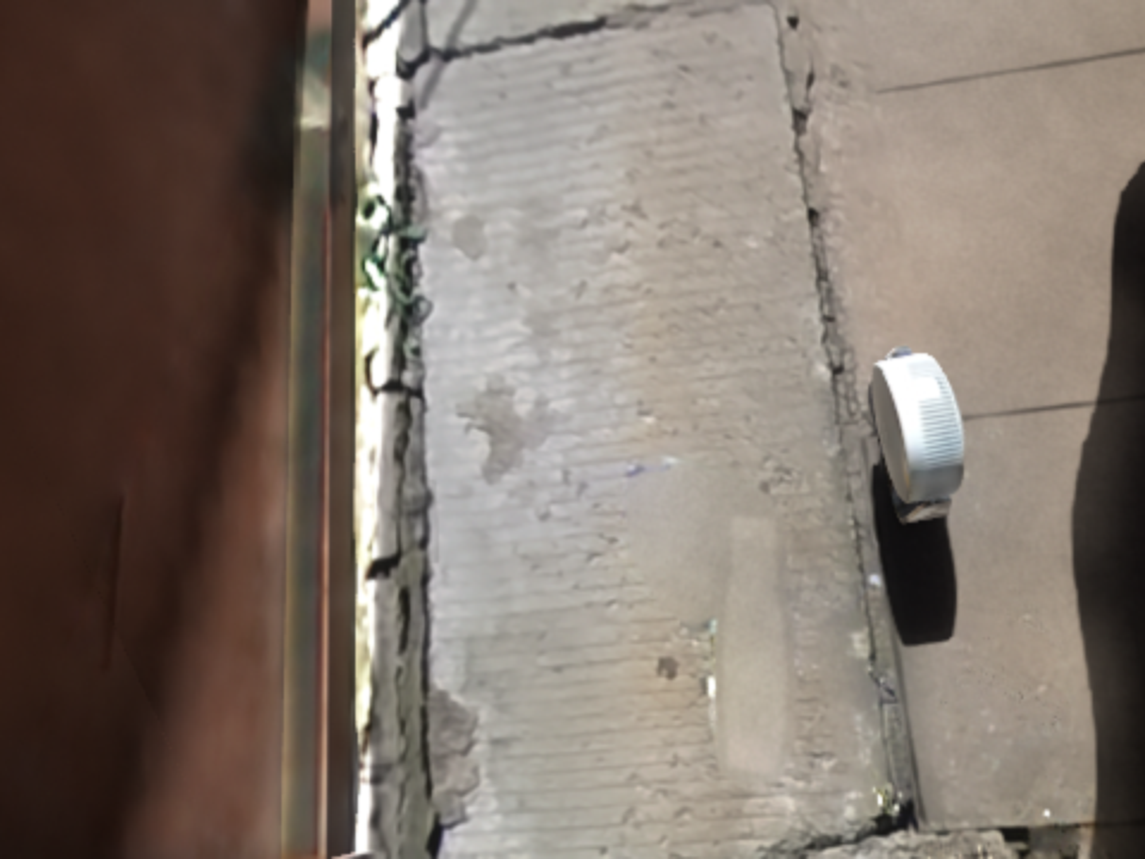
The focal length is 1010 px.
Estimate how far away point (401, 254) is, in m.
1.501
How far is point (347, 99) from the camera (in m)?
1.547
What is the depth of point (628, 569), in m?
1.323
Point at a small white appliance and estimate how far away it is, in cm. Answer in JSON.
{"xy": [931, 430], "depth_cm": 110.2}
